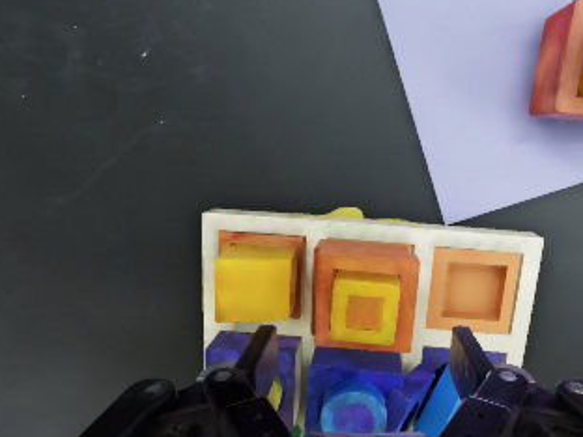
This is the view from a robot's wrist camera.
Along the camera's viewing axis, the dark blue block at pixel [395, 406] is 219 mm out.
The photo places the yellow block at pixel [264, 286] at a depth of 243 mm.
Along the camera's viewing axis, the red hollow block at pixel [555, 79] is 196 mm out.
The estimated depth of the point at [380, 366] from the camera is 230 mm.
